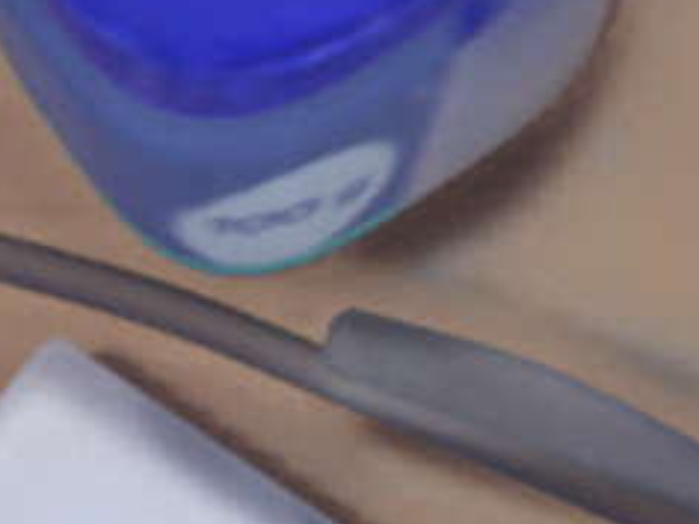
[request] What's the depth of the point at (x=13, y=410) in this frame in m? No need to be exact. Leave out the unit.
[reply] 0.36
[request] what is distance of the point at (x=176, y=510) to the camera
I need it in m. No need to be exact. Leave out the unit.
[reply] 0.36
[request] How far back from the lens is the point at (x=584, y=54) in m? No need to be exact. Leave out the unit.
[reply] 0.40
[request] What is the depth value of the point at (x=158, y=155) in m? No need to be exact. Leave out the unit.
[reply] 0.37
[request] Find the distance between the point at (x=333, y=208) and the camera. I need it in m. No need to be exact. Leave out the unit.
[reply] 0.39
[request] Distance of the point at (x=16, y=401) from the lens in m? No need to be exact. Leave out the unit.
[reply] 0.36
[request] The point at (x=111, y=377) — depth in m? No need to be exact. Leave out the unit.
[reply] 0.36
